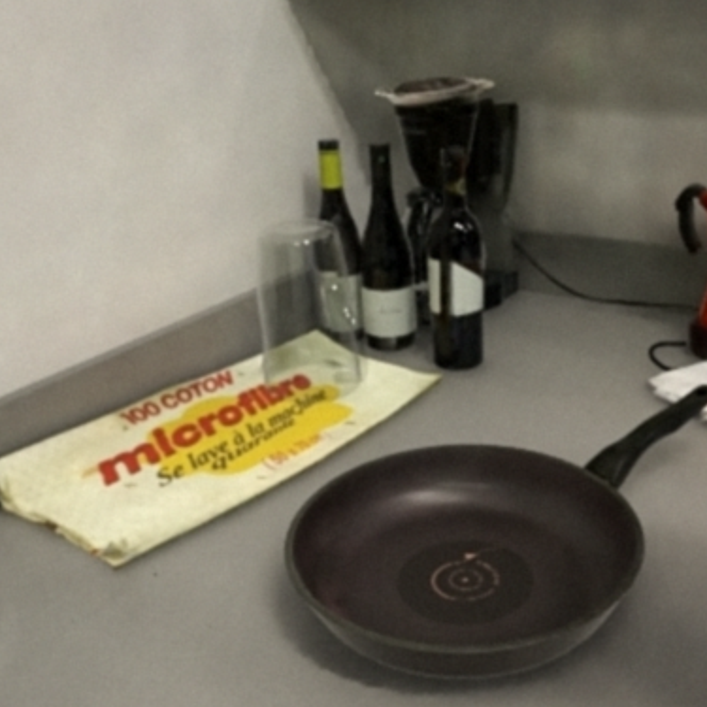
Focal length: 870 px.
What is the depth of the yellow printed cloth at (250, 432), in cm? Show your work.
Real size ≈ 51.2 cm
Edges: (35, 523), (406, 368)
Apparent size = sqrt((406 - 35)^2 + (523 - 368)^2) = 402 px
Depth = focal length * real size / apparent size = 870 * 51.2 / 402 = 110.8 cm
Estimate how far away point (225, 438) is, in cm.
104.5
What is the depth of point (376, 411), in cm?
109.9
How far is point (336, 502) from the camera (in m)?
0.84
